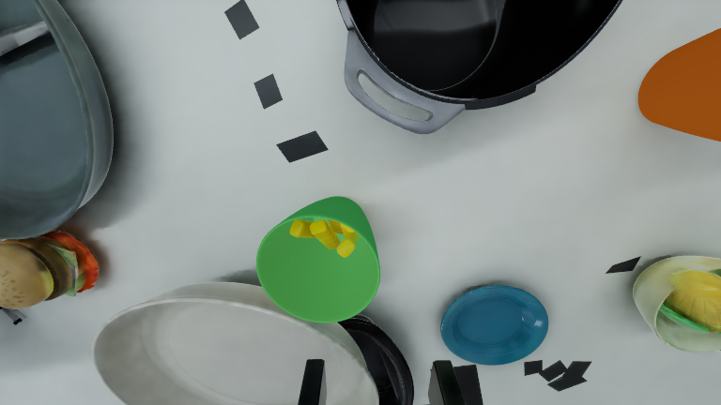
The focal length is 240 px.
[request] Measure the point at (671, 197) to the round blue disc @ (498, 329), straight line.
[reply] It comes to 177 mm.
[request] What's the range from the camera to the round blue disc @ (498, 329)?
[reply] Roughly 245 mm from the viewpoint.
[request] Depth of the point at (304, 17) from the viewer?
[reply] It's about 173 mm away.
